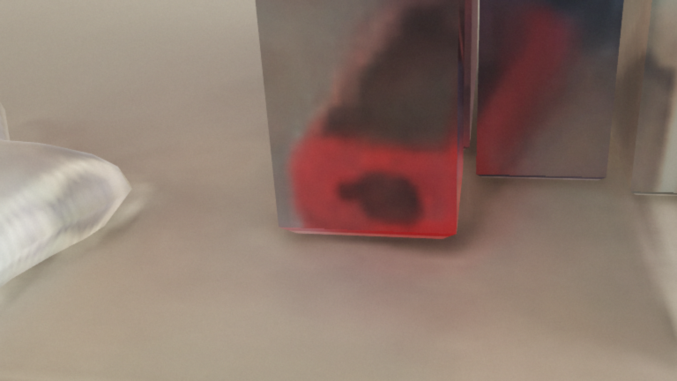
How far away from the viewer does the dark box located at (x=555, y=53) sit? (Unit: inches) Tell me briefly.
Around 9.1 inches.
what depth is pixel (x=282, y=175) at
(Unit: inches) Tell me briefly.
Roughly 8.5 inches.
I want to know how far the dark box located at (x=555, y=53) is from pixel (x=373, y=146). (Unit: inches) Tell me briefly.
Just about 2.5 inches.
What's the distance from my viewpoint to pixel (x=321, y=76)? (Unit: inches) Tell me briefly.
Around 7.9 inches.
How far away does pixel (x=409, y=155) sit from the point where this was shot? (Unit: inches) Tell me briefly.
It's roughly 8.1 inches from the lens.
what is distance of pixel (x=373, y=146) to the camera
(Unit: inches) Tell me briefly.
Close to 8.2 inches.
How far is pixel (x=374, y=209) from me, looking through this camera? (Unit: inches) Tell me briefly.
It's 8.5 inches away.
